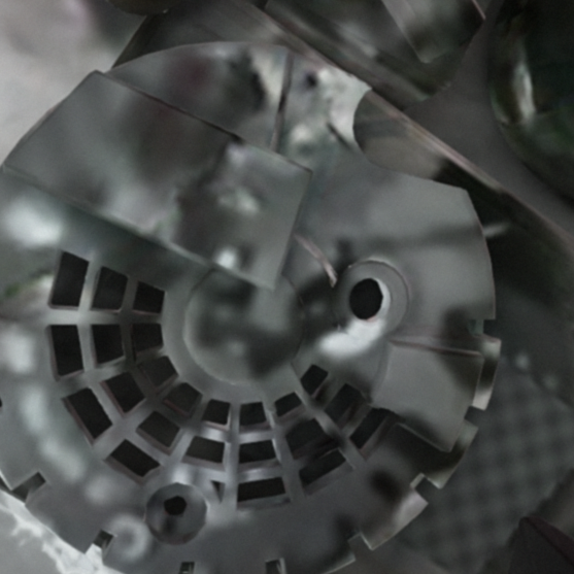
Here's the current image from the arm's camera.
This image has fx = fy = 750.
Can you tell how far the surface at [572, 406] is from the camera?
Roughly 18.6 centimetres.
Estimate the distance from the camera to the vented cover at [238, 192].
Roughly 13.6 centimetres.
Depth comparison between the surface at [135, 302] and the surface at [19, 216]: which is farther?
The surface at [135, 302].
From where the camera stands, is the surface at [115, 347] or the surface at [267, 283] closer?
The surface at [267, 283].
camera to the surface at [333, 344] distance pls
Roughly 14.9 centimetres.
At what distance from the camera does the surface at [269, 417] appear?
Roughly 14.8 centimetres.
